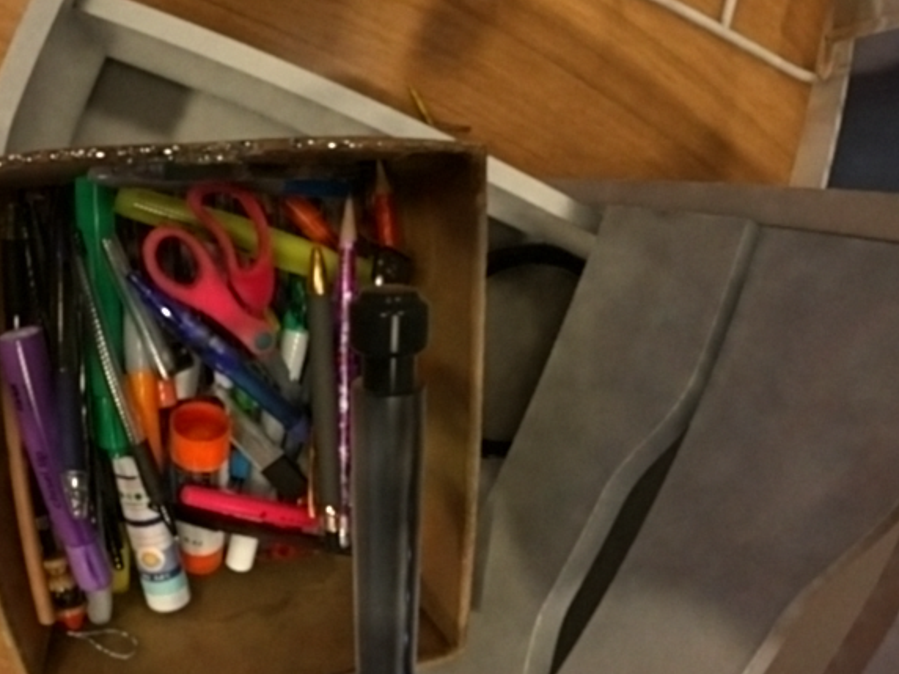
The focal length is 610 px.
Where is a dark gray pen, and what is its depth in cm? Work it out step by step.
Location: (319, 360)
Endpoints: (323, 254), (325, 546)
Size in pixels = sqrt((325 - 323)^2 + (546 - 254)^2) = 292 px
Actual size ≈ 13.1 cm
Distance from the camera = focal length * actual size / size in pixels = 610 * 13.1 / 292 = 27.4 cm
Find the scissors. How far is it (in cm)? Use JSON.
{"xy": [258, 293], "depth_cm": 25.6}
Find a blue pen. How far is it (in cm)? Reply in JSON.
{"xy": [206, 341], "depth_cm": 24.2}
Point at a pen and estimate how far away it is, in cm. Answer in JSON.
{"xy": [382, 446], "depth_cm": 6.5}
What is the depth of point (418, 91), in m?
0.762
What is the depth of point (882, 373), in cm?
15.1
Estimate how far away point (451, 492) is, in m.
0.254
